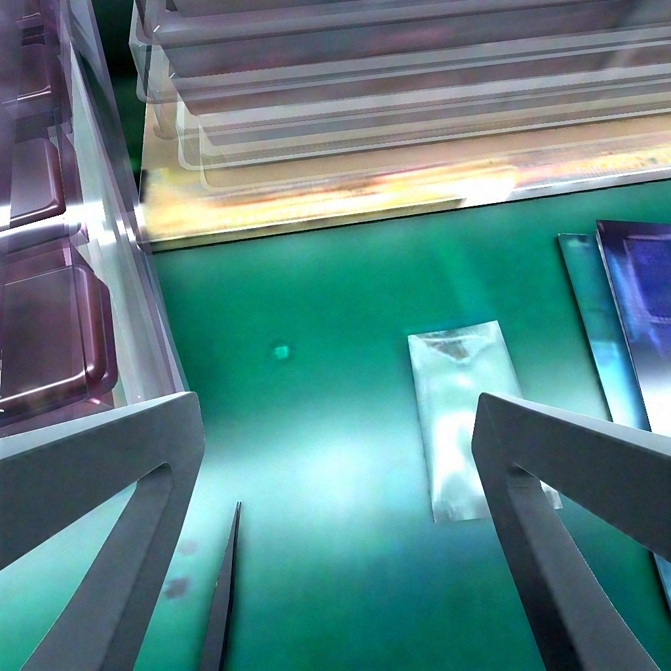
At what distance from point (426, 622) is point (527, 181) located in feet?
0.897

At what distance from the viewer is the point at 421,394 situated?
197mm

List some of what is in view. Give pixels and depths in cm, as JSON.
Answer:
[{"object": "flat board", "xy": [509, 177], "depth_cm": 25.4}, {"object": "dark grey tweezers", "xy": [226, 577], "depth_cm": 15.9}, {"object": "plastic tray", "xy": [107, 289], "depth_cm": 13.1}]

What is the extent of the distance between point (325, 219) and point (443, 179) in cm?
9.0

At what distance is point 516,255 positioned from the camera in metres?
0.241

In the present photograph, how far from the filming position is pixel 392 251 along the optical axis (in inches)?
9.57

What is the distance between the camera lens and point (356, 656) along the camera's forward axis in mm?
153

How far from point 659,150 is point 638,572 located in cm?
28.7

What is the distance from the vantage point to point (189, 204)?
0.245 m

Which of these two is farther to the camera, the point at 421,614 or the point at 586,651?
the point at 421,614

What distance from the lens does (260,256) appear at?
0.794ft

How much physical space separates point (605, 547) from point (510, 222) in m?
0.200

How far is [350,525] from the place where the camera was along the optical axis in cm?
17.4

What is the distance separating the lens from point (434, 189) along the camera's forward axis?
0.250 meters

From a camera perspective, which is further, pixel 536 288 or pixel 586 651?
pixel 536 288

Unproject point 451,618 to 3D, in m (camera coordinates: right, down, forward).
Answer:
(0.052, 0.126, 0.158)

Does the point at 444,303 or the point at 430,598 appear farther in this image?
the point at 444,303

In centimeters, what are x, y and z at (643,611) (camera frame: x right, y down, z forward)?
(13.7, 12.3, 15.9)
